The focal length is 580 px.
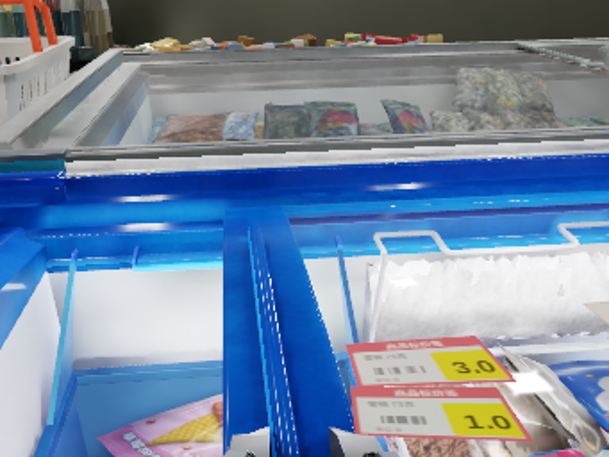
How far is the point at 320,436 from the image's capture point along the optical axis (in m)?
0.225

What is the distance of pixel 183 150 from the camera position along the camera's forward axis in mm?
561

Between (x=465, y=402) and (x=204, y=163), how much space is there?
382 mm

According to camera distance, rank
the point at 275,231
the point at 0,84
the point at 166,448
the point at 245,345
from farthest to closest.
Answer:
the point at 0,84 → the point at 166,448 → the point at 275,231 → the point at 245,345

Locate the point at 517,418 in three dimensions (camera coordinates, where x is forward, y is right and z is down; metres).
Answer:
(0.235, 0.086, 0.078)

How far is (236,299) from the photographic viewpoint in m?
0.331

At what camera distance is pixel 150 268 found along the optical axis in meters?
0.483

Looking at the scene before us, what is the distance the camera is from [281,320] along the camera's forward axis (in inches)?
12.11

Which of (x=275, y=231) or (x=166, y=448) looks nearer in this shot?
(x=275, y=231)

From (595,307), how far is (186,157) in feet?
1.234

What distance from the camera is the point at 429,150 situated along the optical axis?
1.921 ft

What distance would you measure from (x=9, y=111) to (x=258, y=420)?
780mm

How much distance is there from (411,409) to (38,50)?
91.5 centimetres

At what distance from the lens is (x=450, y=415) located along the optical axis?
0.236 m

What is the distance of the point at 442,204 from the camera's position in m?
0.531

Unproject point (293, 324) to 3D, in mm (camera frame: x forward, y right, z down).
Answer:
(304, -6, 51)

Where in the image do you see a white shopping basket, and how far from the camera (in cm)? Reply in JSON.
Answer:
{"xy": [52, 63], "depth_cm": 102.5}

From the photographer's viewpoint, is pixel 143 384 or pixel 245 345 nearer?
pixel 245 345
